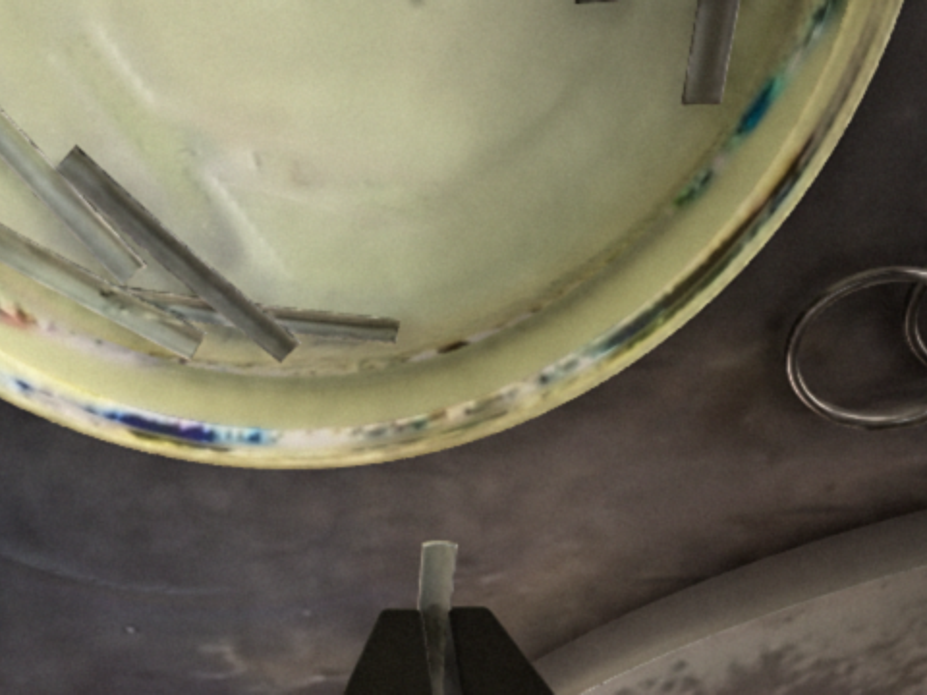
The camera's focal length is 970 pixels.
<question>What left-right shift would put the TCP in line with the thin grey strip seen at (x=95, y=290)? (in inches) Use signs: + is right.</question>
<answer>-1.4</answer>
<question>What is the lateral distance, with direction, from the gripper tips to the grey strips seen at (x=367, y=331)? (in inches) Positive means right.</question>
<answer>-0.2</answer>
<question>Distance of the grey strips seen at (x=367, y=331) from the lens? (in inches)</question>
<answer>4.4</answer>
<question>In the direction the fingers point, how far is the thin grey strip seen at (x=95, y=290) ahead of the jaws? (in inches)</question>
<answer>1.1</answer>
<question>State the up/down offset of the thin grey strip seen at (x=95, y=290) from the gripper's pointing line in the end effector's frame. (in inches) Use signs: + is up.</question>
<answer>+1.1</answer>
